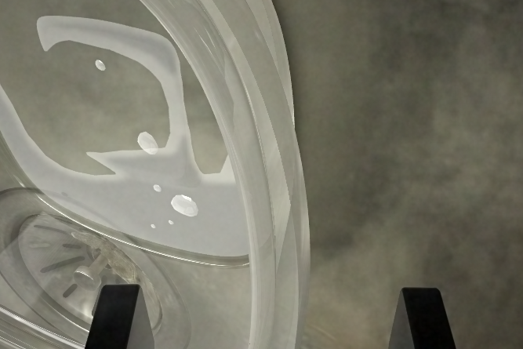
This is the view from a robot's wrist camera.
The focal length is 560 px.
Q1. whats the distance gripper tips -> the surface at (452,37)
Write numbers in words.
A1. seventy-five millimetres

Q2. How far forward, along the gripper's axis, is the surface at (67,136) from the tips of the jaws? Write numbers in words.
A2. ninety-nine millimetres

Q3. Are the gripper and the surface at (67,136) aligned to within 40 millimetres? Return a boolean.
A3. false

